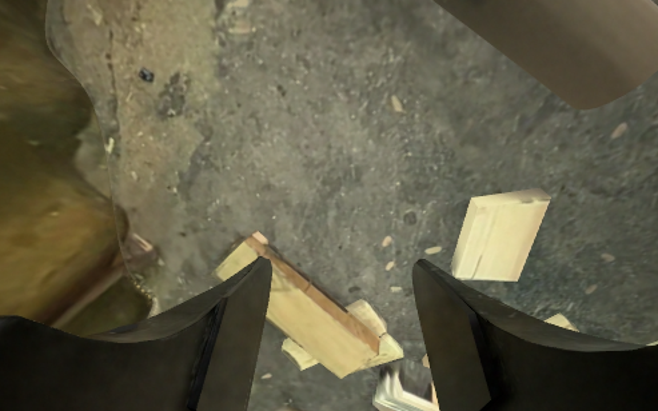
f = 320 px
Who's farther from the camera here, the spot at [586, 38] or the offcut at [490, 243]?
the offcut at [490, 243]
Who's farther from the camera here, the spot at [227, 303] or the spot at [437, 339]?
the spot at [437, 339]
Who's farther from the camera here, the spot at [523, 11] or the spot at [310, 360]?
the spot at [310, 360]
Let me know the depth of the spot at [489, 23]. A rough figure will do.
12 centimeters
